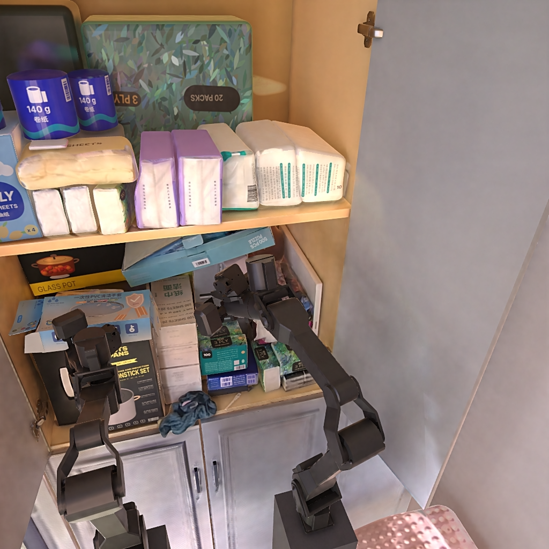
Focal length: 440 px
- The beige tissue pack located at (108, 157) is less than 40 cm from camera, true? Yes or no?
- no
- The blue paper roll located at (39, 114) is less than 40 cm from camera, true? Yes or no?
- no
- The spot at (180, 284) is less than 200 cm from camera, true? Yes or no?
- yes
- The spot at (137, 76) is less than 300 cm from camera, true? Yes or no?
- yes
